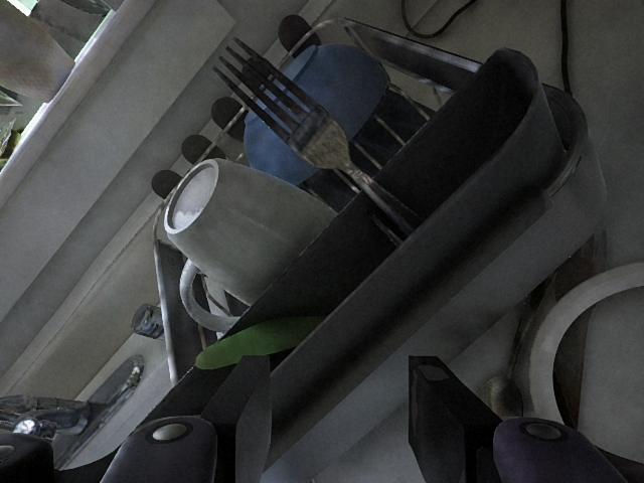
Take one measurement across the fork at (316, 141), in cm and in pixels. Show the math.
Actual size ≈ 2.6 cm
Edge pixels: (301, 157), (337, 120)
Size in pixels = √((337 − 301)² + (157 − 120)²) = 52 px
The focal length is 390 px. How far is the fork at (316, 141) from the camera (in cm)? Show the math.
Depth = focal length × actual size / size in pixels = 390 × 2.6 / 52 = 19.5 cm
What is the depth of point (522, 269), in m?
0.21
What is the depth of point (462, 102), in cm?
19.9
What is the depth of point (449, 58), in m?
0.26
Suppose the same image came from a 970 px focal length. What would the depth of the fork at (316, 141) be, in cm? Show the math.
Depth = focal length × actual size / size in pixels = 970 × 2.6 / 52 = 48.5 cm
